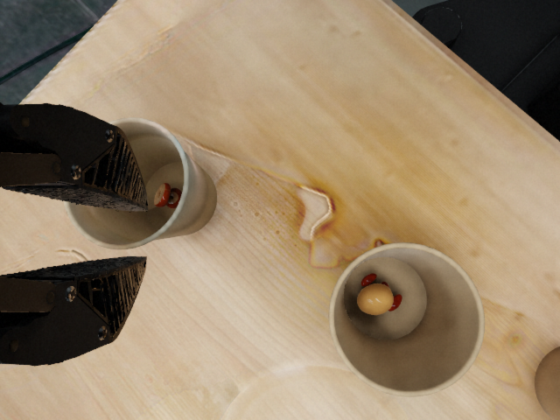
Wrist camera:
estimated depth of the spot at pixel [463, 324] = 21 centimetres
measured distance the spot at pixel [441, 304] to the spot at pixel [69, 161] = 21 centimetres
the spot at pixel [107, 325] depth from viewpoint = 15 centimetres
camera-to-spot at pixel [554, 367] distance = 24 centimetres
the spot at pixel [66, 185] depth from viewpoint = 13 centimetres
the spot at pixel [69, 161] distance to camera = 12 centimetres
